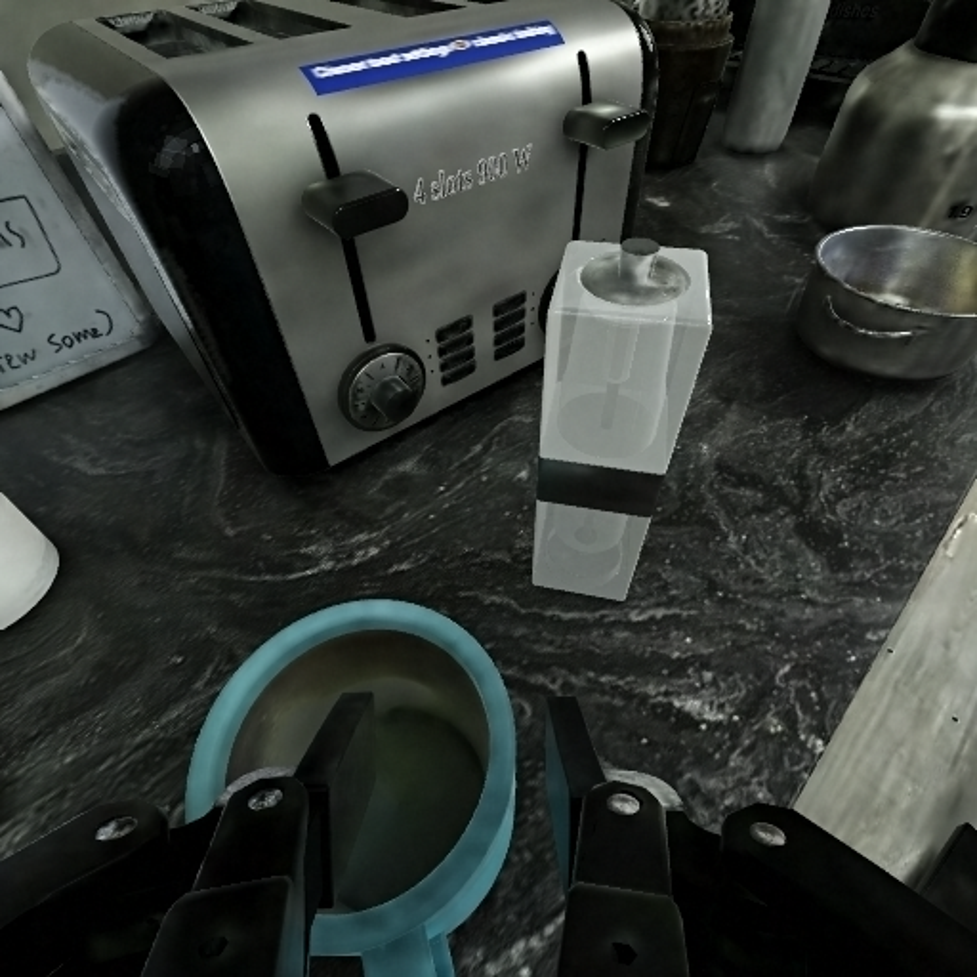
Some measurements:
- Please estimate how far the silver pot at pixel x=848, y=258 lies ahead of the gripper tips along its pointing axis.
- 11.3 in.
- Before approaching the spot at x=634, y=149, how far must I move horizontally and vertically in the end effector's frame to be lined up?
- Right by 3.5 in / up by 9.4 in.
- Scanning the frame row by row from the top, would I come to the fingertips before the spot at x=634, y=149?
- No.
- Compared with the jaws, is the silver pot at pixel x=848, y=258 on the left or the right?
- Right.
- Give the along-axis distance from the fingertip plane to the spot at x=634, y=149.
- 7.7 in.
